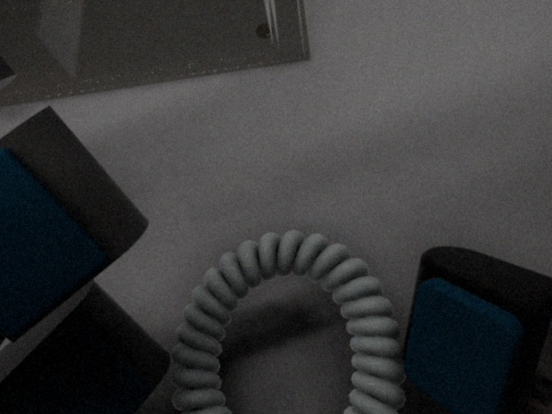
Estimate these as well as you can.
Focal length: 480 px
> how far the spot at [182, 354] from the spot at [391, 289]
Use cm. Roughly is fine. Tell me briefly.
Close to 6 cm.
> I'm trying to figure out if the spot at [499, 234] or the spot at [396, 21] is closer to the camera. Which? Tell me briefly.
The nearer one is the spot at [499, 234].
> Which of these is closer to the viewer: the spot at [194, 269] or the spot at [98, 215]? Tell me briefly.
That's the spot at [98, 215].
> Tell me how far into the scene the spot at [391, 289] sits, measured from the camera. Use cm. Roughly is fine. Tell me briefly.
I'd say 13 cm.
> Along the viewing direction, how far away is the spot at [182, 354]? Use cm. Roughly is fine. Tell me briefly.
Approximately 10 cm.
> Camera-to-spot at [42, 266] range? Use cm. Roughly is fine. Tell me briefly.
Roughly 7 cm.
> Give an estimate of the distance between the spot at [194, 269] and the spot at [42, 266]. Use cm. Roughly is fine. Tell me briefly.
roughly 7 cm
